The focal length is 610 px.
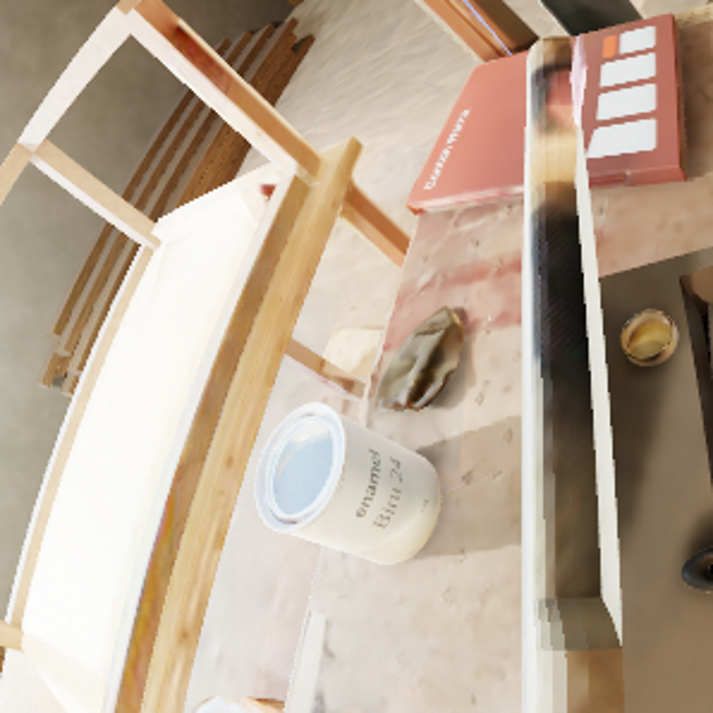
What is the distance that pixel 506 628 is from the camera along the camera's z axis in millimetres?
428

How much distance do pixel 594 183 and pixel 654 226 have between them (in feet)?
0.28

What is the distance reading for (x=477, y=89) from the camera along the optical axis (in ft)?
2.48

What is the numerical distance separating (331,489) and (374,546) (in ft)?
0.25

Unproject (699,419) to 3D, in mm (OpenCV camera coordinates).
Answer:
(204, 41, 327)

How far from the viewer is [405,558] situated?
0.52 meters

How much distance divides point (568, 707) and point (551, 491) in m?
0.07

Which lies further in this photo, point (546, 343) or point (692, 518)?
point (692, 518)

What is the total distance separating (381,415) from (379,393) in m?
0.02

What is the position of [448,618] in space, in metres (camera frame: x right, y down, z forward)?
(0.066, 0.214, 0.467)

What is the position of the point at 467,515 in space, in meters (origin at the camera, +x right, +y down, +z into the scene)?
(0.090, 0.135, 0.500)

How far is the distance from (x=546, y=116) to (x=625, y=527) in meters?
0.24

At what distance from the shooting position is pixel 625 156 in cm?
52.0

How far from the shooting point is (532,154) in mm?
238

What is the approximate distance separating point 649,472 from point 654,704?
0.465 feet

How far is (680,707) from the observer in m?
0.26

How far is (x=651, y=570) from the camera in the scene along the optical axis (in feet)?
1.01

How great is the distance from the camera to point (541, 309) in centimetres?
21.3

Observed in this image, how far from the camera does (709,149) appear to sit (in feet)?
1.57
